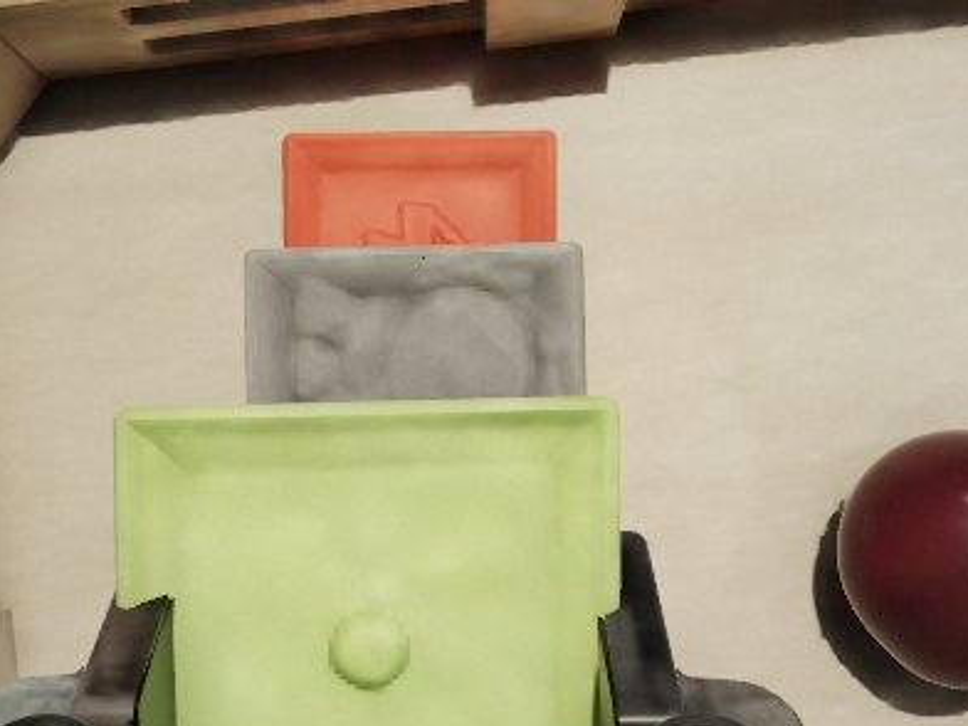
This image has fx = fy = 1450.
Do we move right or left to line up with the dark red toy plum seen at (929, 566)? Right.
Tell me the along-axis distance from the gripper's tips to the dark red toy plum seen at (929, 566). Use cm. ~9.3 centimetres.
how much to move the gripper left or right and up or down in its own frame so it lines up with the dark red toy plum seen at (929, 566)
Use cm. 10.0 centimetres to the right, 5.7 centimetres down.
